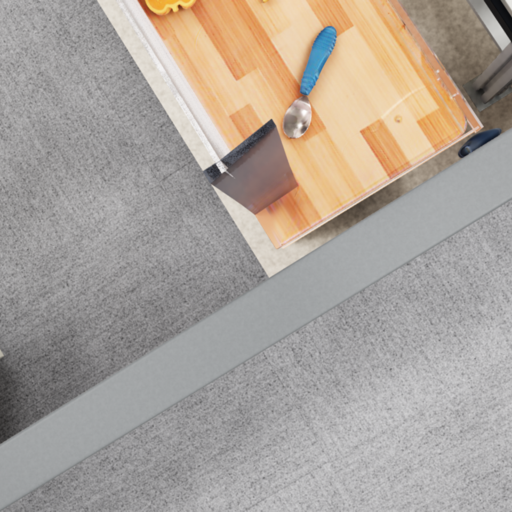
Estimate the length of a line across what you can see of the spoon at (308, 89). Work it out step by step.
Actual size ≈ 14.0 cm
Endpoints: (289, 138), (333, 27)
Size in the image = sqrt((333 - 289)^2 + (138 - 27)^2) = 119 px
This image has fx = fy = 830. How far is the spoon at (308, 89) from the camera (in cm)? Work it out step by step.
Distance from the camera = focal length * actual size / size in the image = 830 * 14.0 / 119 = 97.6 cm
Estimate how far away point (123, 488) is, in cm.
155.6
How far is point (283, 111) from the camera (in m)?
0.99
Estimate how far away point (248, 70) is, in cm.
99.8
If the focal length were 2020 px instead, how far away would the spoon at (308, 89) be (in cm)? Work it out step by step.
Distance from the camera = focal length * actual size / size in the image = 2020 * 14.0 / 119 = 237.6 cm
